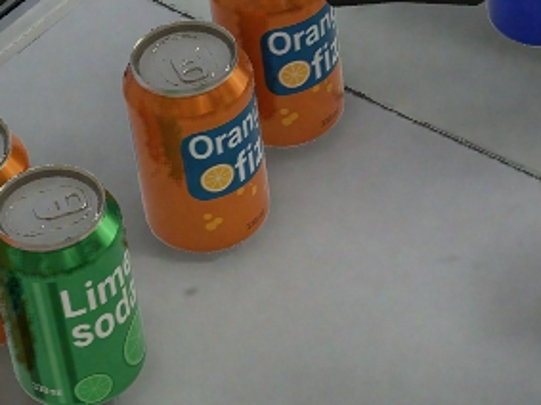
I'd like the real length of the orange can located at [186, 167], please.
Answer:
0.121 m
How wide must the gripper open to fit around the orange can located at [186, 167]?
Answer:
0.064 m
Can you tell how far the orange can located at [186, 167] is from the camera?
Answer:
1.213 m
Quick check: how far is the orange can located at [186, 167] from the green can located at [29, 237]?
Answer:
0.115 m
